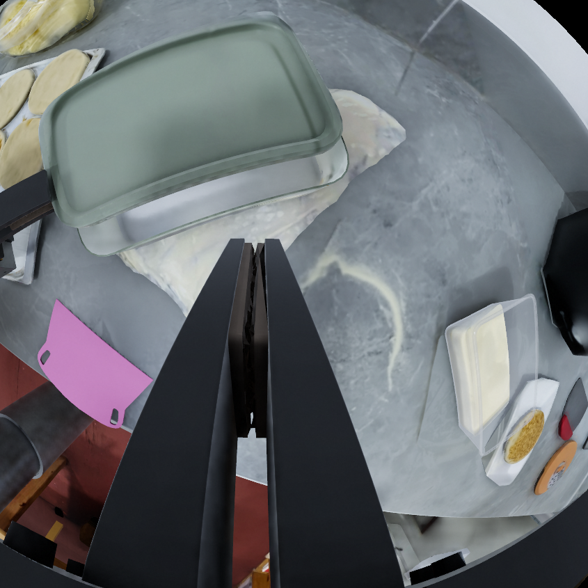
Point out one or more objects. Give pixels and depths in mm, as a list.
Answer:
- pink plastic scraper (99, 375): 249 mm

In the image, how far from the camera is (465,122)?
27.7 centimetres

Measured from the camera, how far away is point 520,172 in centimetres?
29.3

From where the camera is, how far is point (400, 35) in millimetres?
246

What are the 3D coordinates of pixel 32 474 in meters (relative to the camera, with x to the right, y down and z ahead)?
(-0.479, 0.327, 0.278)

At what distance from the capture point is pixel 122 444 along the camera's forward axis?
1.147 meters

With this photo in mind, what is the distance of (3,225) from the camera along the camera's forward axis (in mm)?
117

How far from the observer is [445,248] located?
0.937ft

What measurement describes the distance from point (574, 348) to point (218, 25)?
60.2 cm

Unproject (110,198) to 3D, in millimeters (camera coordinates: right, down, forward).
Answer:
(-119, -66, 153)

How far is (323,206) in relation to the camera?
264mm

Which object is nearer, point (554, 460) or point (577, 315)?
point (577, 315)

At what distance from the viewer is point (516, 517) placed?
54.0 cm

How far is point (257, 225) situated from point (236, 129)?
103mm

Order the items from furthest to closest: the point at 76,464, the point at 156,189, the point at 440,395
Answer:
the point at 76,464 → the point at 440,395 → the point at 156,189

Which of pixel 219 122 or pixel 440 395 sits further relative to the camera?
pixel 440 395

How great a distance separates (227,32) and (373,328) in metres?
0.307

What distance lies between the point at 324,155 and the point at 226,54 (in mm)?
117
